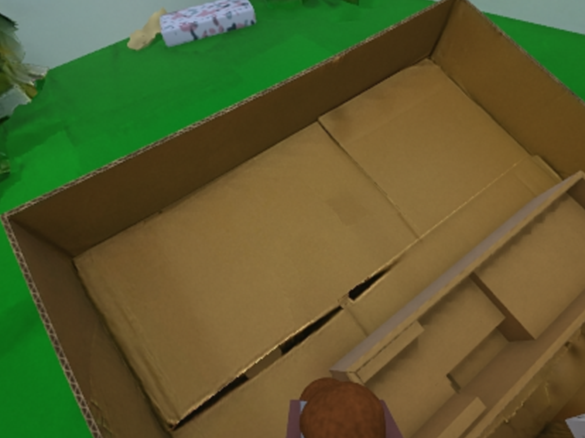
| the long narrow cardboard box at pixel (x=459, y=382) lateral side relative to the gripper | right |
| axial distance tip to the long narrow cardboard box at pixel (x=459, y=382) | 15.1cm |
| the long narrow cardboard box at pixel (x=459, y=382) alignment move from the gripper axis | 11.7cm right, 7.8cm down |
